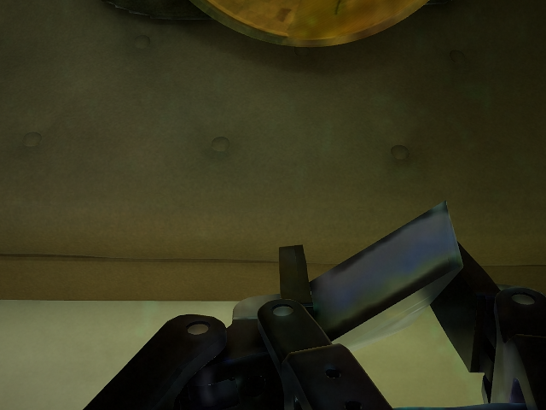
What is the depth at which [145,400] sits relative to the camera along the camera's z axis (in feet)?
0.315

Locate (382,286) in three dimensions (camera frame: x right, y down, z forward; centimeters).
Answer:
(2.6, 2.0, 13.6)

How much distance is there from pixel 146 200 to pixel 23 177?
0.104 m

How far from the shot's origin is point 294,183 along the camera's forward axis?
47.2 cm

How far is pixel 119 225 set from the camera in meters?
0.458

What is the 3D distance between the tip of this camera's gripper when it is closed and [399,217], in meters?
0.309

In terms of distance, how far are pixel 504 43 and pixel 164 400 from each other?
1.901 feet

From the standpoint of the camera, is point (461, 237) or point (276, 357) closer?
point (276, 357)

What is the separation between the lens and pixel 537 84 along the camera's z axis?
0.550 meters

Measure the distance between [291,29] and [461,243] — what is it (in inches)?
9.36

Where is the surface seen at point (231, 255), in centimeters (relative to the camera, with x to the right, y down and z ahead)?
(-3.6, 4.4, 48.6)

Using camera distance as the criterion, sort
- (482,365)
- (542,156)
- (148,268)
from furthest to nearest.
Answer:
(148,268) → (542,156) → (482,365)

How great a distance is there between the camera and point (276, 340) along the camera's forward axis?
4.40 inches

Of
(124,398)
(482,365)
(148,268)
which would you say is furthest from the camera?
(148,268)

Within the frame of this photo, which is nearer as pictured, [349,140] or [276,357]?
[276,357]

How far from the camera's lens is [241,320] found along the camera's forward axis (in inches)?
5.17

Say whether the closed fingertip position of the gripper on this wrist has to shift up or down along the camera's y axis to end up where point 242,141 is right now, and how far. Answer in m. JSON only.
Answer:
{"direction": "up", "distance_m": 0.076}

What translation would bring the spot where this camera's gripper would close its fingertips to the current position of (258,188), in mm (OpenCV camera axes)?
(-39, -34, 297)

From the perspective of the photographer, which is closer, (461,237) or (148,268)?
(461,237)

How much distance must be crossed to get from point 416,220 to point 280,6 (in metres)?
0.422

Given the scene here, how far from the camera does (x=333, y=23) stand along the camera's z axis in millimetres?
500

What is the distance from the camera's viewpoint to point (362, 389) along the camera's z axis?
90mm

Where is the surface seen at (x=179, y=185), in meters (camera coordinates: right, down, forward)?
(-0.077, -0.016, 0.464)

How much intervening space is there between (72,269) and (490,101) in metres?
0.429

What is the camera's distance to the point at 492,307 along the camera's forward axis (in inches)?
5.23

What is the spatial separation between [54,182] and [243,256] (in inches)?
6.61

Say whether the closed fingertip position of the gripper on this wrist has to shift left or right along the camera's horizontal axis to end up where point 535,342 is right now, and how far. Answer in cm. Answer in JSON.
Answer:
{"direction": "right", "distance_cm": 2.0}
